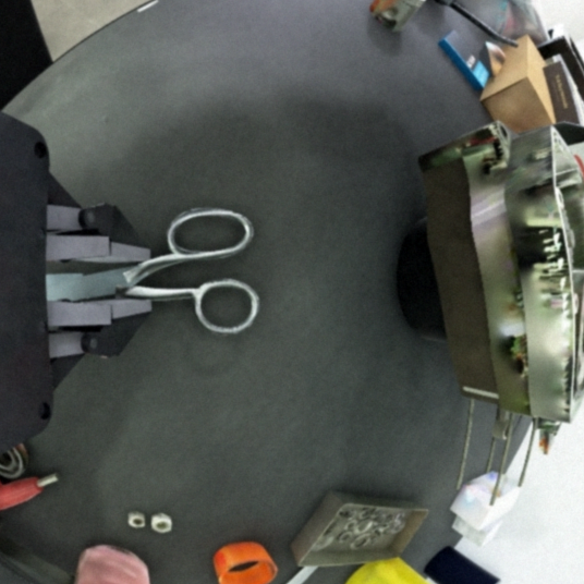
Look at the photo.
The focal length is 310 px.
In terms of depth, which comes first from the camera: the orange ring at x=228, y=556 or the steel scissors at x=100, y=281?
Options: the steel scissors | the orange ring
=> the steel scissors
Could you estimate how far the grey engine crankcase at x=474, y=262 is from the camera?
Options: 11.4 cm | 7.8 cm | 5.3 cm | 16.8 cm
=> 16.8 cm
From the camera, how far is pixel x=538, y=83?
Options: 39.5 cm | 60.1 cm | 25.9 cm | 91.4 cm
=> 25.9 cm
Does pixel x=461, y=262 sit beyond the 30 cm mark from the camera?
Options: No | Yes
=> No
